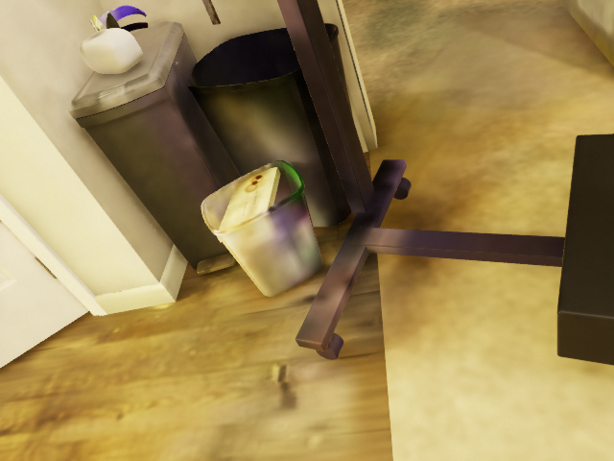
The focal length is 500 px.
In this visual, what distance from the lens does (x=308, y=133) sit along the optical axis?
127.1 cm

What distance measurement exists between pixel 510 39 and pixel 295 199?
134.2 cm

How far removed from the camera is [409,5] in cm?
261.0

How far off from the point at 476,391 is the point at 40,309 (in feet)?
4.069

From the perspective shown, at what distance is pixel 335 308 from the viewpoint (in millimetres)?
1119

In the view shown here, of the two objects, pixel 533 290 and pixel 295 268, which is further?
pixel 295 268

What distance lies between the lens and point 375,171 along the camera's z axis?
1.638 meters

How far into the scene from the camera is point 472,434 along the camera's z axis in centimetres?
93.5

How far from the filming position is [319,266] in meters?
1.380

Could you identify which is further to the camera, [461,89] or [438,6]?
[438,6]

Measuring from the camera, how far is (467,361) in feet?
3.430

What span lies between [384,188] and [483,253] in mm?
365

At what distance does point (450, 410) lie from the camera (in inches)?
38.65

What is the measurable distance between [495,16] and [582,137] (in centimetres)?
137.2

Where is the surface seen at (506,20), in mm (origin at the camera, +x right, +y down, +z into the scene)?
(851, -896, 2127)

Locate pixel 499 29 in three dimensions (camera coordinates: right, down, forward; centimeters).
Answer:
(80.8, -84.4, 208.9)

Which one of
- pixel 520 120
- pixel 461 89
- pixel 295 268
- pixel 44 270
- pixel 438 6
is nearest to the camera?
pixel 295 268

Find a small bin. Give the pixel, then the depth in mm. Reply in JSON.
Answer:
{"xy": [270, 253], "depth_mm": 1266}
